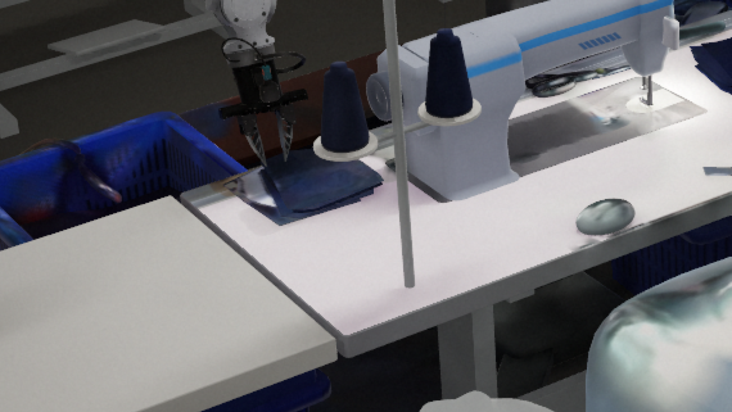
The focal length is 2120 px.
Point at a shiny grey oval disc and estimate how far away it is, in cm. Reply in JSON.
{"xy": [610, 222], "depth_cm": 317.4}
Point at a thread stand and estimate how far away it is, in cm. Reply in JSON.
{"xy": [329, 155], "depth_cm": 290.7}
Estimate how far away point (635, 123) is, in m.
3.487
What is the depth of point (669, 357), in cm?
297.8
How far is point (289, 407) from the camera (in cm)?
363.5
